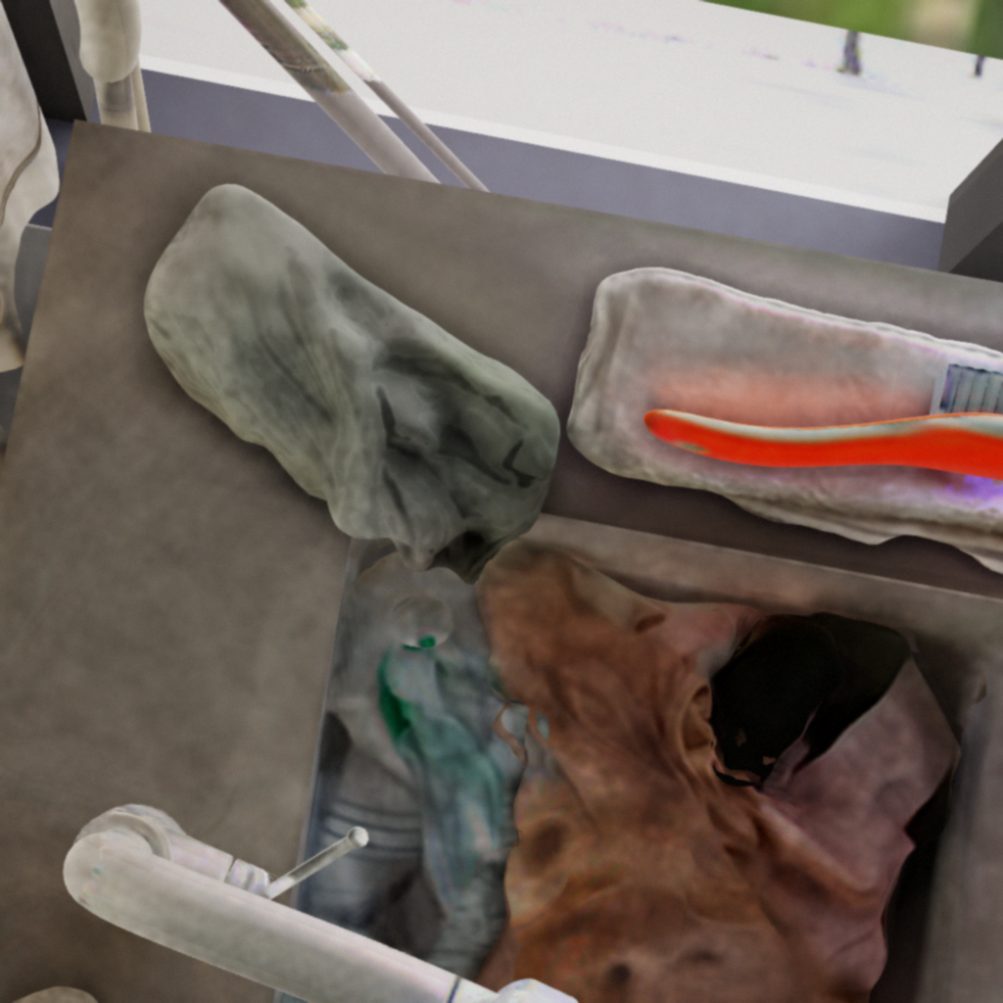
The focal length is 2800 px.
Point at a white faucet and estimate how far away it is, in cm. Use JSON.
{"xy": [280, 936], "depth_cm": 96.0}
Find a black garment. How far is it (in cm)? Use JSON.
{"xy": [770, 694], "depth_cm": 130.8}
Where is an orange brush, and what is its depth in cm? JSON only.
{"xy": [969, 426], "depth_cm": 118.5}
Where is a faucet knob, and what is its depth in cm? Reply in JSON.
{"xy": [260, 886], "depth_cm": 114.2}
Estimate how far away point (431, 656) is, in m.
1.297
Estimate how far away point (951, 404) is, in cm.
119.6
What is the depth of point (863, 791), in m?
1.325
